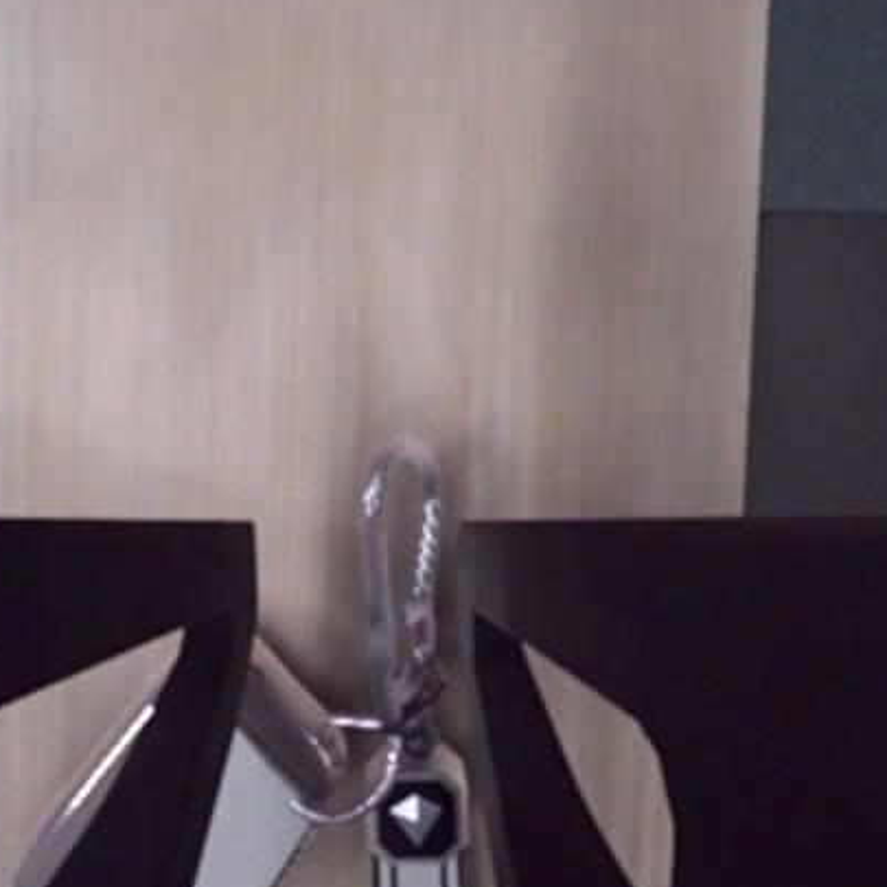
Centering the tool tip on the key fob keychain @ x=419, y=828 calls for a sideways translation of 1.0 cm right.
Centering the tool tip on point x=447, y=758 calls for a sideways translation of 1.5 cm right.
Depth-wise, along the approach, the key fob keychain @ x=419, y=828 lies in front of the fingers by 1.4 cm.
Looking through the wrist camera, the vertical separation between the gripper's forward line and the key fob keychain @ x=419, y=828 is 5.5 cm down.
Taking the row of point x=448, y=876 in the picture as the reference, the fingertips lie above it.
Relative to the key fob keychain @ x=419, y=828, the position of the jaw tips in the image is higher.
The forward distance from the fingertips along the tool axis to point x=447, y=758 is 2.0 cm.
